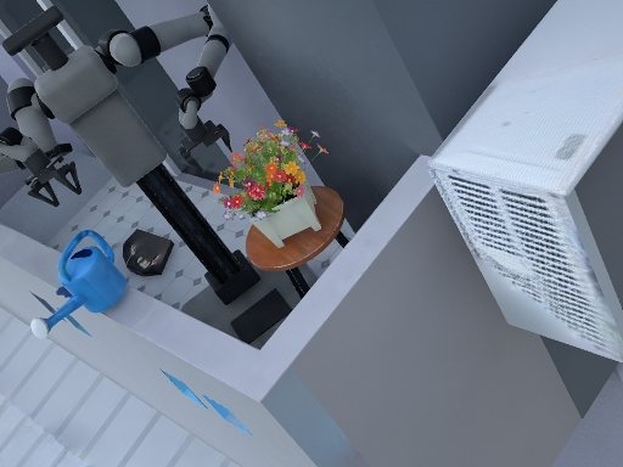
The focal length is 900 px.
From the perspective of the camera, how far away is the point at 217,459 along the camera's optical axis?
3.092 m

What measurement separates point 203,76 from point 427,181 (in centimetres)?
64.4

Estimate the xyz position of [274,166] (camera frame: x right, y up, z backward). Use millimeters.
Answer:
(-92, 168, -2231)

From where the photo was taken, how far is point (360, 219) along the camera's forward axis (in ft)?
8.907

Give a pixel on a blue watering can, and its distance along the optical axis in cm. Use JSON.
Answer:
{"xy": [95, 287], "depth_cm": 231.0}

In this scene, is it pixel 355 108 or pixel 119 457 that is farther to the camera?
pixel 119 457

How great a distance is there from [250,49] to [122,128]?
19.43 inches

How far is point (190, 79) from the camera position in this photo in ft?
7.556

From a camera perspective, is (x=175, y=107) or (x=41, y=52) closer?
(x=41, y=52)

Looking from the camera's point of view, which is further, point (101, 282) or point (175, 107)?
point (175, 107)

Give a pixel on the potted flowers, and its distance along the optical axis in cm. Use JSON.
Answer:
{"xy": [281, 193], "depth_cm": 233.3}

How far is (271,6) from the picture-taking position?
2.112 meters

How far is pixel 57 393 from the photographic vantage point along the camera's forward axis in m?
3.795

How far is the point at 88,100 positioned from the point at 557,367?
154.4cm

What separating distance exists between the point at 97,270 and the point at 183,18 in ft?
2.410

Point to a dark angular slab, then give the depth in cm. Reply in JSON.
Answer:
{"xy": [144, 260], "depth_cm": 394.1}

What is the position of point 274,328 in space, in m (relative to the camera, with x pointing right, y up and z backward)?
(-0.123, -0.316, -2.976)

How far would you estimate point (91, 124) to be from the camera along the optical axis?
2552 mm

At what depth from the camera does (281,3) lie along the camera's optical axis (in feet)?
6.799

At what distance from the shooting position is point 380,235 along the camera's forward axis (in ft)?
6.744
